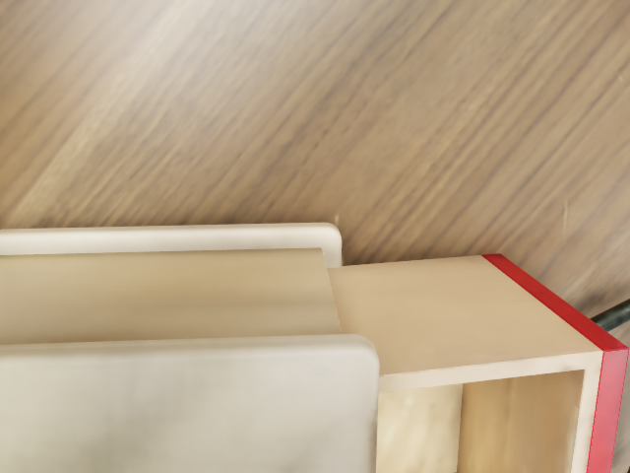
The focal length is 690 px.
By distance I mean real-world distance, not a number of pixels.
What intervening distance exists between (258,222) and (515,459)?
13.7cm

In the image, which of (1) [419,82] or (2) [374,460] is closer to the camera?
(2) [374,460]

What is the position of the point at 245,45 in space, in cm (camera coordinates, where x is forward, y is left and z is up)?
(26.2, 2.6, 7.2)

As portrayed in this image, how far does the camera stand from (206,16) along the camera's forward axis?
25.7cm

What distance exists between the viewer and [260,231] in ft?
0.903

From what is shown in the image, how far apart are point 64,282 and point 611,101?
0.223 meters

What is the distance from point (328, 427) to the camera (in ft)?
0.614

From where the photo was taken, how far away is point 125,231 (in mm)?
273

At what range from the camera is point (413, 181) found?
0.283m

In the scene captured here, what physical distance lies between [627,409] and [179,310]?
0.226 metres

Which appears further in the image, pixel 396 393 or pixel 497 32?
pixel 396 393

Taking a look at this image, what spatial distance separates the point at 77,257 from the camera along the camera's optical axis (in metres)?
0.267

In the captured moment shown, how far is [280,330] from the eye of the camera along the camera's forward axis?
207 millimetres

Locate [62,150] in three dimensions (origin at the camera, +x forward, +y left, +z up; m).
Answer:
(0.269, 0.099, 0.034)

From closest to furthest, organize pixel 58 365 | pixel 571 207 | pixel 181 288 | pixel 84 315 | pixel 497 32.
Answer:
1. pixel 58 365
2. pixel 84 315
3. pixel 181 288
4. pixel 497 32
5. pixel 571 207

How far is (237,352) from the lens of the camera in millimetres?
179

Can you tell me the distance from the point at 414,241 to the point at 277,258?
6.3 cm

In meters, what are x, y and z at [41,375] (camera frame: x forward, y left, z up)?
(0.176, 0.070, -0.036)

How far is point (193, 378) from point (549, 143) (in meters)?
0.180

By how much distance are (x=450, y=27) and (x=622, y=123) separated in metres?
0.083

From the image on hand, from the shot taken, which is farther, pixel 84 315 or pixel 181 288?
pixel 181 288

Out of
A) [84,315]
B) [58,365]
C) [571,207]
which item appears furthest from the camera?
[571,207]

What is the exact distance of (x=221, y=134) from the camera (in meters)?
0.272
